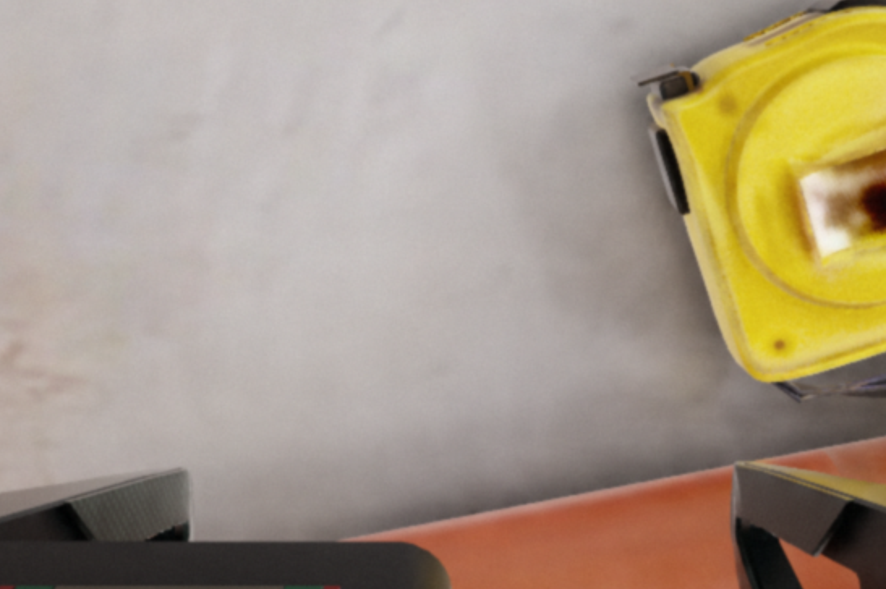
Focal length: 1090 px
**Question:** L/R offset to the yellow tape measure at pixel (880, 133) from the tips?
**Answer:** 3.5 inches to the right.

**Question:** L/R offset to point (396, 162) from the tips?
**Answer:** 0.8 inches to the left.

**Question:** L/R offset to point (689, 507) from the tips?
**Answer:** 2.0 inches to the right.

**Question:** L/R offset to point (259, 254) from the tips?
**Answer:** 2.2 inches to the left.

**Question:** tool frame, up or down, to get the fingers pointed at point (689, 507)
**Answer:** Down.

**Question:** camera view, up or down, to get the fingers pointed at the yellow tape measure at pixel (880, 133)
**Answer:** Up.

